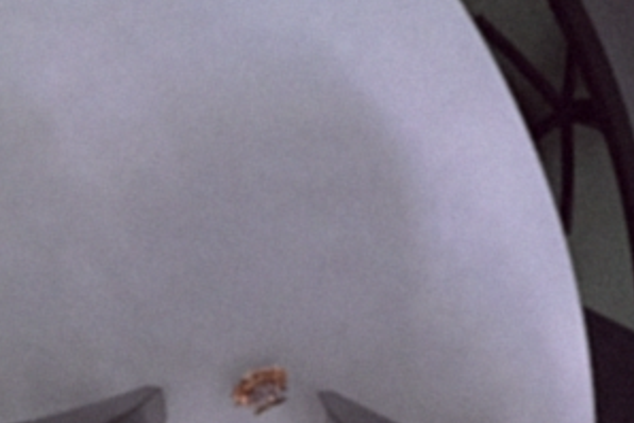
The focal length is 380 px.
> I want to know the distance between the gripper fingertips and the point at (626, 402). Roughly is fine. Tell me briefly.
Something like 17 inches.
